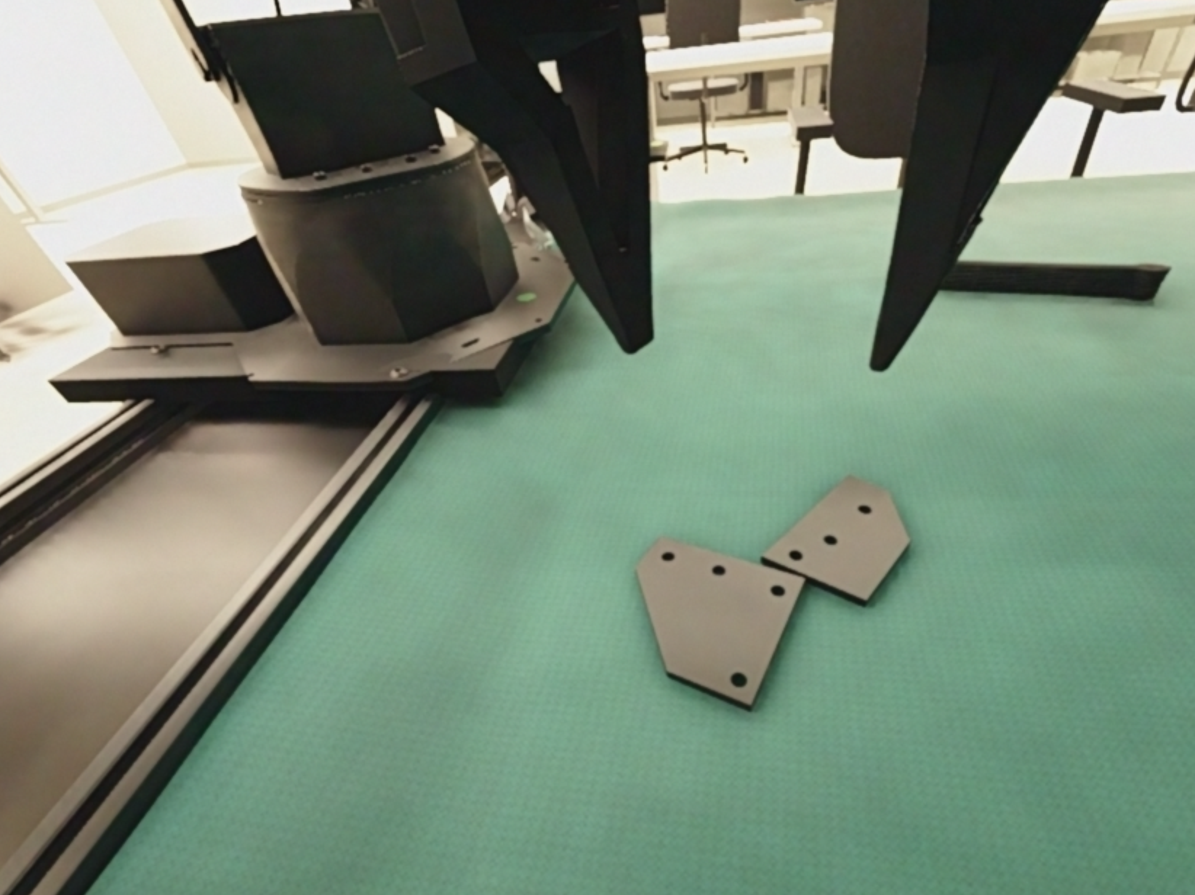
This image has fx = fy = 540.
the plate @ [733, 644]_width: 52 mm
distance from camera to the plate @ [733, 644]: 173 mm
